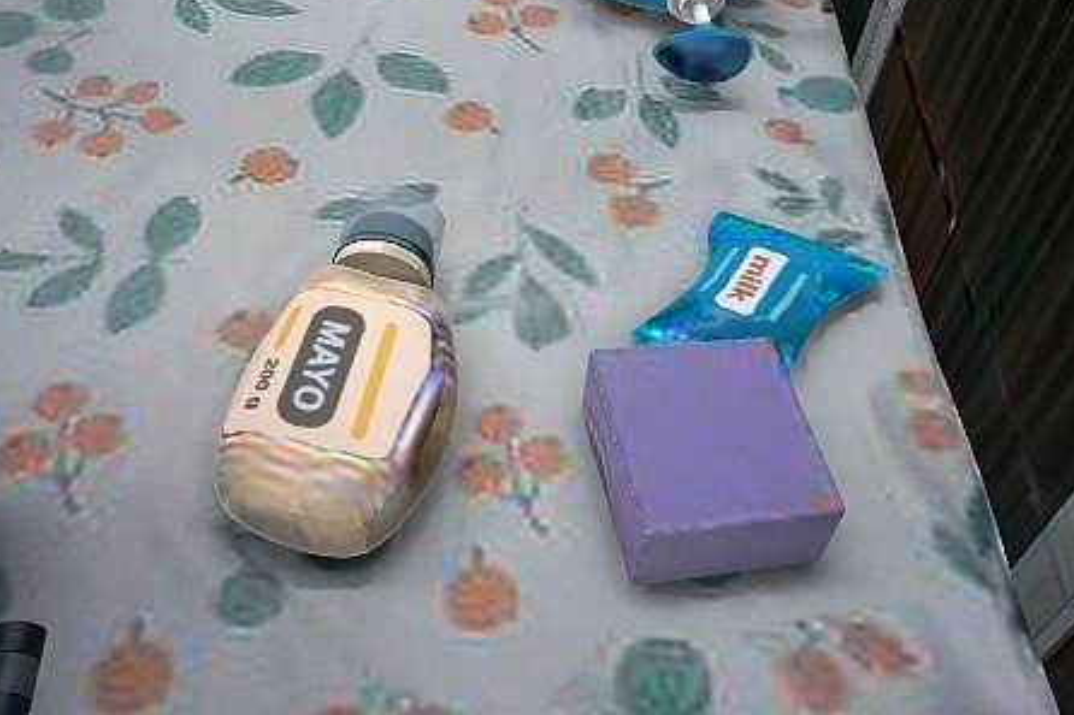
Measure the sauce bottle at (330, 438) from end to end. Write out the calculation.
Physical size ≈ 12.5 cm
Opposite edges: (278, 543), (420, 260)
Apparent size = √((420 - 278)² + (543 - 260)²) = 317 px
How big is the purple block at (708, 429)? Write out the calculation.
Physical size ≈ 8.6 cm
Opposite edges: (697, 342), (727, 572)
Apparent size = √((727 - 697)² + (572 - 342)²) = 232 px
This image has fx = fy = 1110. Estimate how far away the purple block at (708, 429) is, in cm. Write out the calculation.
Depth = focal length × physical size / apparent size = 1110 × 8.6 / 232 = 41.1 cm
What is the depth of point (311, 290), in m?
0.44
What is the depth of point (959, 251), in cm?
88.7
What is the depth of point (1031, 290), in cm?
77.0
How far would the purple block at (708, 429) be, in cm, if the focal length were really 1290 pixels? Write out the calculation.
Depth = focal length × physical size / apparent size = 1290 × 8.6 / 232 = 47.8 cm
